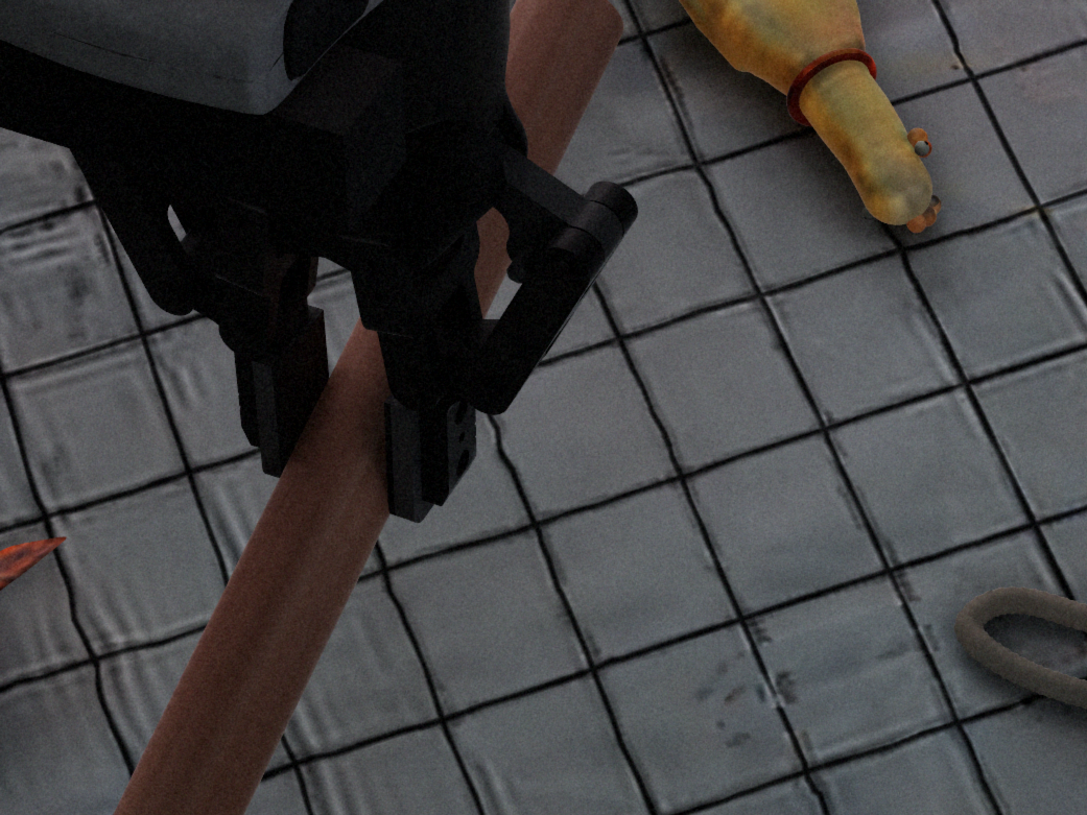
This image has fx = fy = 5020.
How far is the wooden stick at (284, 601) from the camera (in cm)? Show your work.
True span ≈ 2.6 cm
Edges: (231, 575), (335, 626)
Apparent span = √((335 - 231)² + (626 - 575)²) = 116 px
Distance from the camera = focal length × true span / apparent span = 5020 × 2.6 / 116 = 112.5 cm
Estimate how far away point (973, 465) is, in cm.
125.3
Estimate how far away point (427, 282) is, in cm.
109.8
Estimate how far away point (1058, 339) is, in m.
1.27
